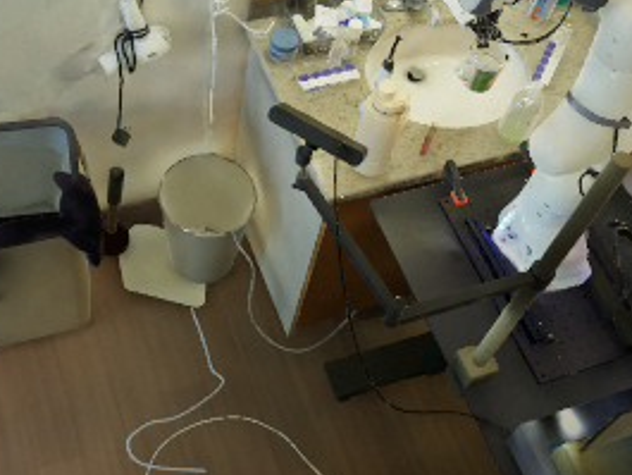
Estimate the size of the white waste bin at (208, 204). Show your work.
True size ≈ 37.2 cm
Edges: (200, 155), (222, 276)
Apparent size = √((222 - 200)² + (276 - 155)²) = 123 px
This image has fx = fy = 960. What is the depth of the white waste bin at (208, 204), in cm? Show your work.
Depth = focal length × true size / apparent size = 960 × 37.2 / 123 = 290.3 cm
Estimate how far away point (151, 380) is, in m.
2.722
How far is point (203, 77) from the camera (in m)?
2.569
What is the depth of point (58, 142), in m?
2.471
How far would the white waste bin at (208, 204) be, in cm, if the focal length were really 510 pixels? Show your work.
Depth = focal length × true size / apparent size = 510 × 37.2 / 123 = 154.2 cm
